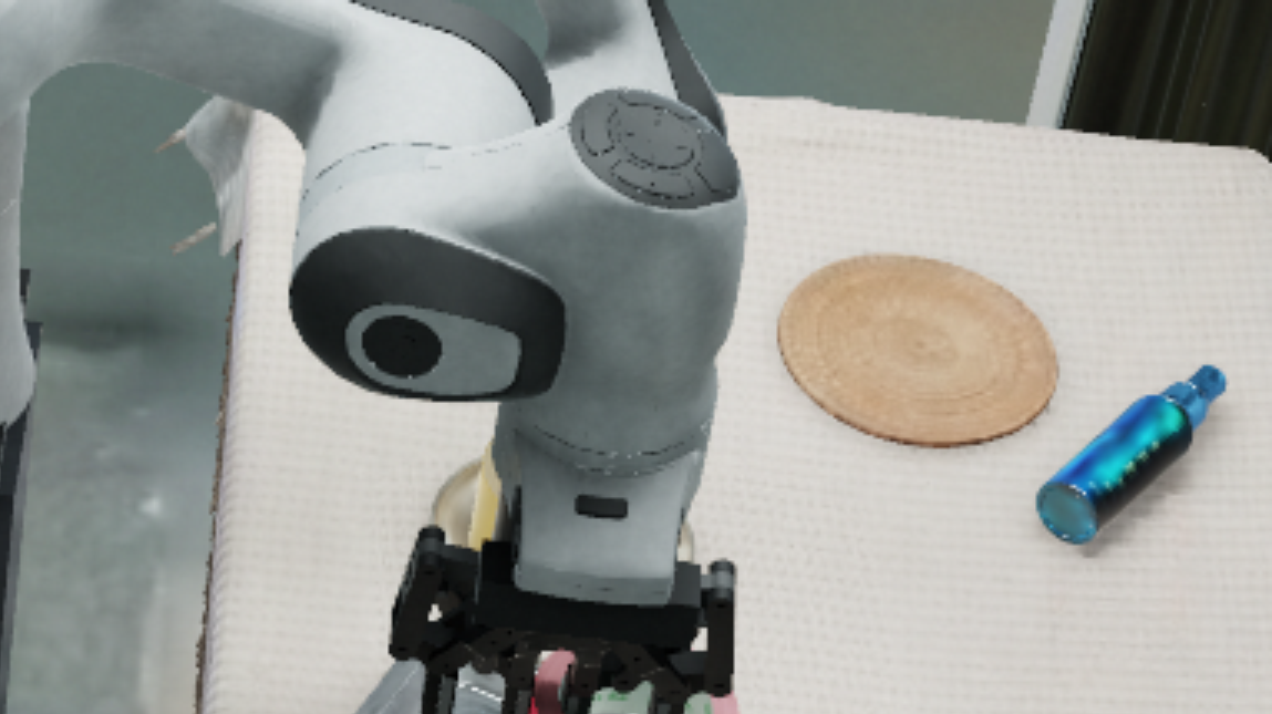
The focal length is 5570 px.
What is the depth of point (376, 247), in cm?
218.9
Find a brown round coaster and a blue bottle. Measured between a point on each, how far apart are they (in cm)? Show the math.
Brown round coaster: at (901, 343), depth ≈ 309.6 cm
Blue bottle: at (1100, 503), depth ≈ 297.8 cm
Difference across the image ≈ 13.0 cm
Depth difference = 309.6 - 297.8 = 11.8 cm
Straight-line distance = √(difference across the image² + depth difference²) = √(13.0² + 11.8²) = 17.6 cm
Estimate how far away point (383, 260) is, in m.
2.188
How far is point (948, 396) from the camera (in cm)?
306.8
